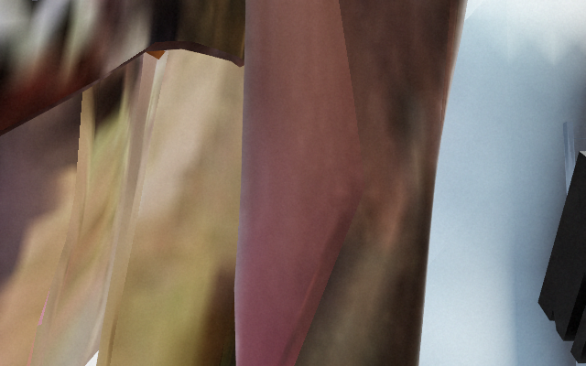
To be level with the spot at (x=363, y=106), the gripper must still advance 0.5 inches.
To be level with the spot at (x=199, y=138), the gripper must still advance 2.7 inches.
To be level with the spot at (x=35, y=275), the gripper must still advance 1.6 inches.
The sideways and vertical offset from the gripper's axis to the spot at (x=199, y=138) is 0.9 inches left and 0.5 inches down.
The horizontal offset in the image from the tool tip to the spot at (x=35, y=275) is 2.4 inches left.
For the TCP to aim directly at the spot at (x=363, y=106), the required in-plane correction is 0.5 inches right and 0.5 inches up.
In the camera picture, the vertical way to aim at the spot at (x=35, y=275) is down.
